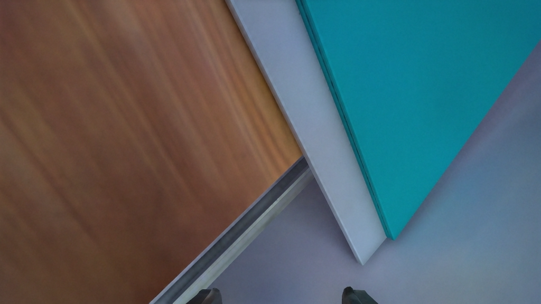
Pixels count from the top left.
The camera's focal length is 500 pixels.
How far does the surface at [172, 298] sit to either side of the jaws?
4.5 cm left

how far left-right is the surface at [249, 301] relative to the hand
1.2 cm left

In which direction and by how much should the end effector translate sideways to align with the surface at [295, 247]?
0.7 cm right

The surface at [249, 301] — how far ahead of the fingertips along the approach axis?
3.2 cm

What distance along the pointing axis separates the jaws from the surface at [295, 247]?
5.5 cm

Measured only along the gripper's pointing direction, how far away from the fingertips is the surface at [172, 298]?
3.6 cm

